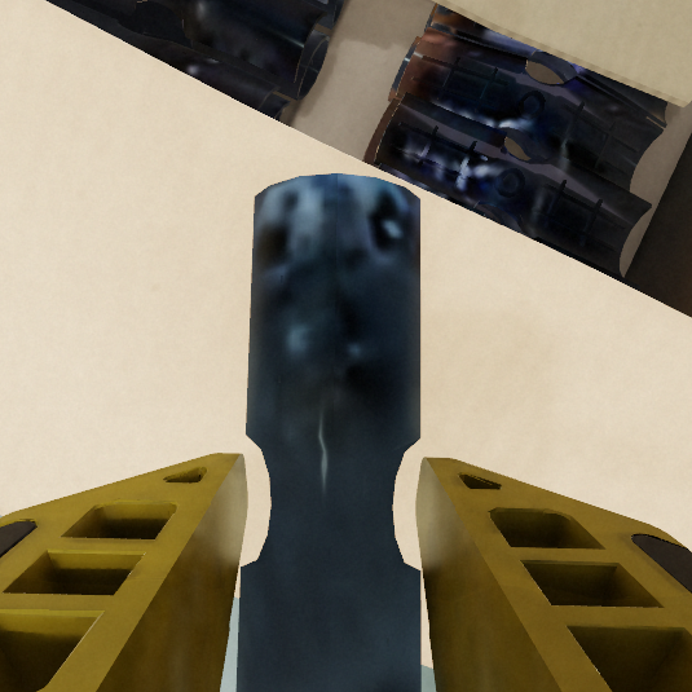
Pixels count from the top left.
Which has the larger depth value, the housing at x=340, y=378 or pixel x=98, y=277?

pixel x=98, y=277

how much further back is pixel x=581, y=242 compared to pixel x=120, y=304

around 9.9 cm

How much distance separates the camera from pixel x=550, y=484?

around 14.8 cm

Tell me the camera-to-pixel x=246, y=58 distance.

around 23.2 cm

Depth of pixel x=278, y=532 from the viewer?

around 9.0 cm

